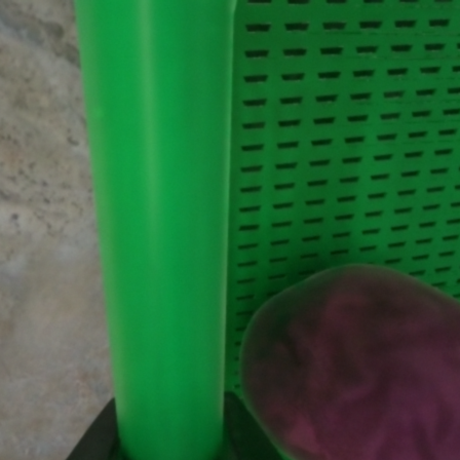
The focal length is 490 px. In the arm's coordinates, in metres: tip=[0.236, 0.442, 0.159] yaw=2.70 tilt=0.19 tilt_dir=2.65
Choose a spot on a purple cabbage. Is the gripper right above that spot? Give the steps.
Purple cabbage: at (343, 344)
Spot straight below the gripper: (123, 242)
Offset right in the picture ≈ 0.049 m
Offset up in the picture ≈ -0.007 m
Picture right, in the arm's axes = (cos(yaw), sin(yaw)) = (cos(2.70), sin(2.70)) = (-0.904, 0.427)
Picture up, in the arm's axes = (-sin(yaw), cos(yaw)) = (-0.427, -0.904)
Move = offset right * picture right + offset up * picture up = 0.049 * (-0.904, 0.427) + (-0.007) * (-0.427, -0.904) = (-0.041, 0.027) m
Goal = tip + move = (0.236, 0.442) + (-0.041, 0.027) = (0.195, 0.469) m
Length of the move = sqrt((-0.041)^2 + 0.027^2) = 0.049 m
Lined up (within 0.02 m)? 0.049 >= 0.02, so no
